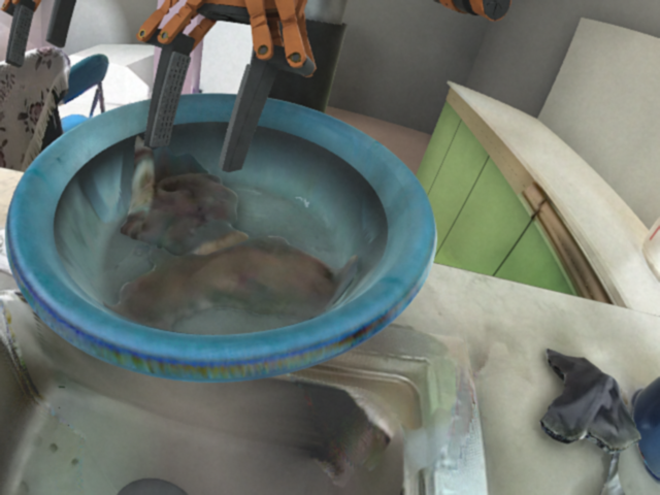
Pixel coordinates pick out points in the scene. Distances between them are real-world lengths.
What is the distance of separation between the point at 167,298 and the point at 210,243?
6.5 centimetres

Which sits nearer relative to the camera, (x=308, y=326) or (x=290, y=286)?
(x=308, y=326)

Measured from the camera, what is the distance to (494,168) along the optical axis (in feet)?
3.502

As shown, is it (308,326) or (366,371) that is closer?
(308,326)

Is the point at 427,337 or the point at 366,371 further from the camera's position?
the point at 427,337

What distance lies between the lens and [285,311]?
0.255 metres

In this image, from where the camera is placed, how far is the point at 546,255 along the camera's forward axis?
0.731 m

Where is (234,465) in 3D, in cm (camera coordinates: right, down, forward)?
(-11.2, 25.5, 32.9)

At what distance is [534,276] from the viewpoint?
761mm

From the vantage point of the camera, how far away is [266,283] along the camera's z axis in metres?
0.266

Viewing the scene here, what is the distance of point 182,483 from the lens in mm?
295

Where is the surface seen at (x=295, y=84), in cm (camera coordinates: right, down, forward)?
(-5.7, -26.8, 51.0)

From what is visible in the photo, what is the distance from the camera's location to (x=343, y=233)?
12.91 inches

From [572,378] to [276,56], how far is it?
1.255 ft

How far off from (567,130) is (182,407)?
6.243 feet

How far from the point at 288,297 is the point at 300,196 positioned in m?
0.143

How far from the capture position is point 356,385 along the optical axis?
0.850 feet

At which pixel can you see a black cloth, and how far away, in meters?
[570, 417], 0.232 meters

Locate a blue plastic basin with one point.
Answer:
[330, 186]
